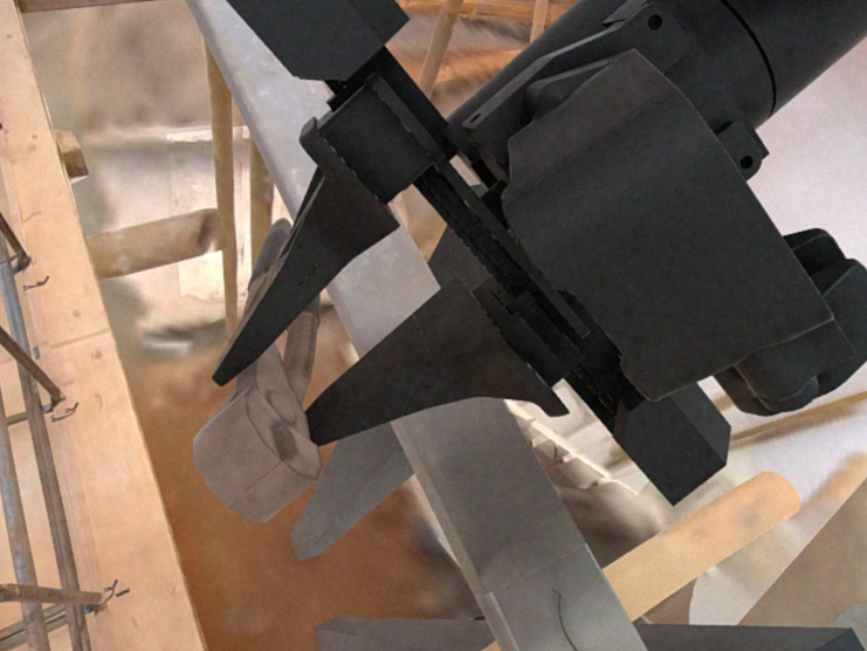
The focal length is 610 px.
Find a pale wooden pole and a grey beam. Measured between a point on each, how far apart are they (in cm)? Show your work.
Pale wooden pole: pixel (681, 549), depth: about 87.2 cm
Grey beam: pixel (506, 505), depth: about 46.9 cm
Offset across the image: about 40.0 cm
Depth offset = 87.2 - 46.9 = 40.3 cm
Total distance = sqrt(offset across the image^2 + depth offset^2) = sqrt(40.0^2 + 40.3^2) = 56.8 cm
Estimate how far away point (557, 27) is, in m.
0.155
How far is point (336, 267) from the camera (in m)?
0.155
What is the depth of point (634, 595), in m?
0.822
